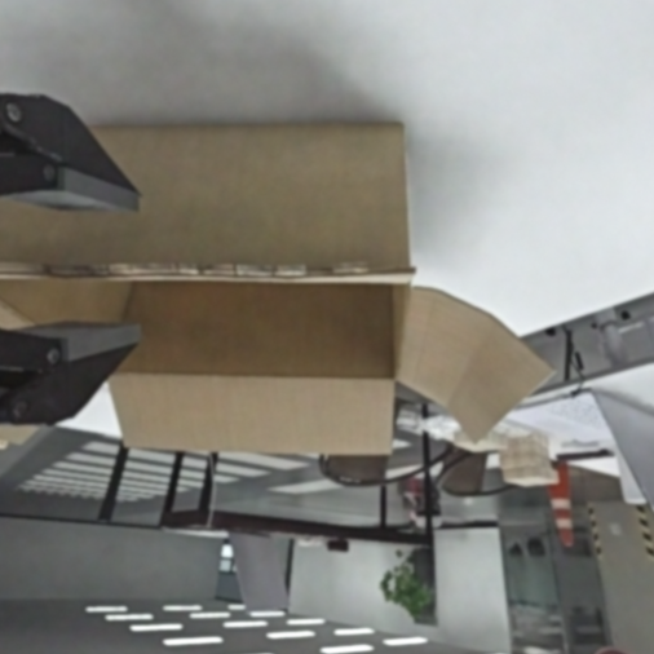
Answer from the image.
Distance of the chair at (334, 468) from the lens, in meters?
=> 1.793 m
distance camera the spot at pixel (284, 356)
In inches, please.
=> 13.4 in
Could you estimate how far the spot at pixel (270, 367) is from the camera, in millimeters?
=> 338 mm
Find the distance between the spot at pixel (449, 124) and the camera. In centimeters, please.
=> 24.5 cm
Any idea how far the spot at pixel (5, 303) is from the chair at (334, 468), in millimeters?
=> 1650 mm
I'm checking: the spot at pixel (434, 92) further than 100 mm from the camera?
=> yes
